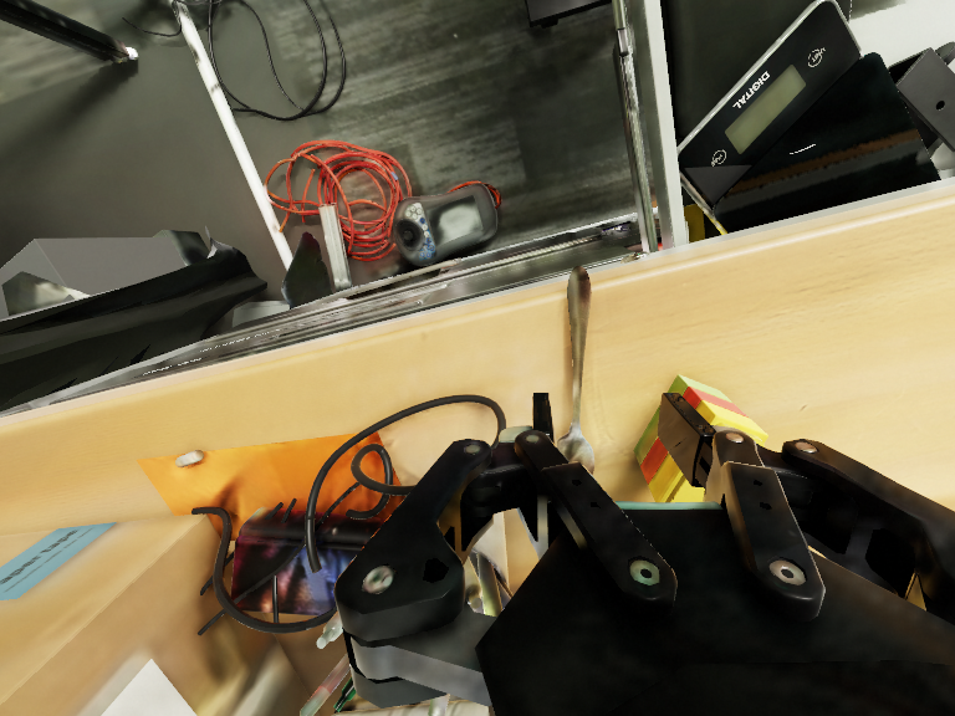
[request] what's the forward distance to the spoon from the fingertips along the approach axis
[reply] 8.2cm
[request] Fingertips to the black pronged bracket at 943,100, what's the distance?
[reply] 38.3cm
[request] How far away from the fingertips is the surface at 363,449?
[reply] 17.6cm
[request] how much further does the gripper need to advance to be level with the surface at 61,574
[reply] 4.9cm
[request] Using the camera on my hand, how far up or down is the surface at 61,574 from where I point?
[reply] 15.1cm down
[request] How far vertically does the spoon sit from the gripper's forward line, in the gripper's own frame?
[reply] 2.3cm up
[request] Left or right of the gripper: the surface at 61,574?
[reply] Left
